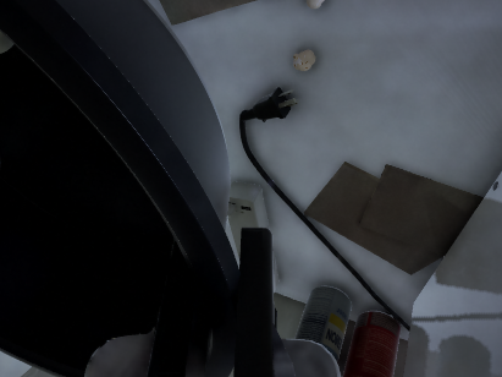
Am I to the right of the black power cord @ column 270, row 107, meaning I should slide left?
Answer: No.
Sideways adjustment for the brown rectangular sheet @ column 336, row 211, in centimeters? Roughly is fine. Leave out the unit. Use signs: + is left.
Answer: -10
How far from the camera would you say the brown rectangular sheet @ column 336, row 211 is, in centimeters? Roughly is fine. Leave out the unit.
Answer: 54
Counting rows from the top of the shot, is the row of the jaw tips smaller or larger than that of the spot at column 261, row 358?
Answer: Smaller.
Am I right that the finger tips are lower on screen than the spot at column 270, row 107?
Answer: Yes.
